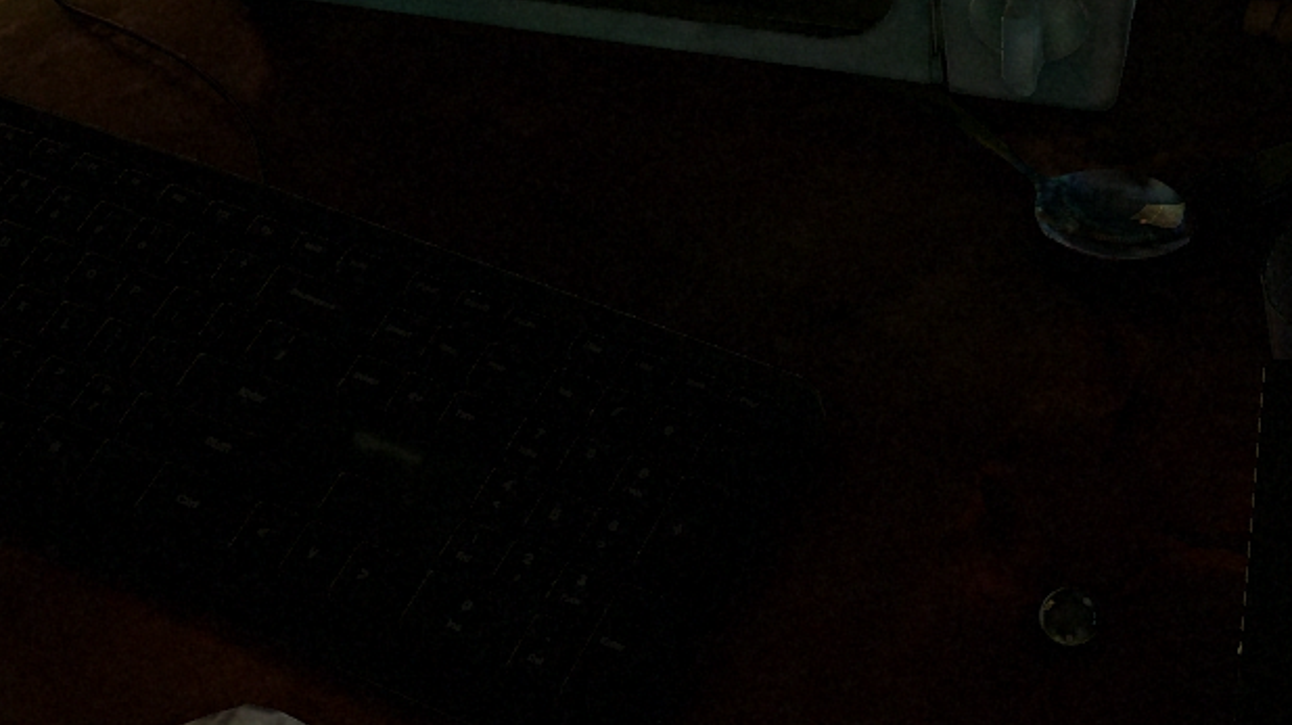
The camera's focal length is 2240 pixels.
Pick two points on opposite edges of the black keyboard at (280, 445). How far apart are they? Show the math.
Actual size ≈ 14.3 cm
Edge pixels: (220, 616), (362, 219)
Size in pixels = √((362 − 220)² + (616 − 219)²) = 422 px
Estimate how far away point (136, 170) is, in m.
0.787
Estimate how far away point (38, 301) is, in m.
0.751
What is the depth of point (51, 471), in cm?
71.1
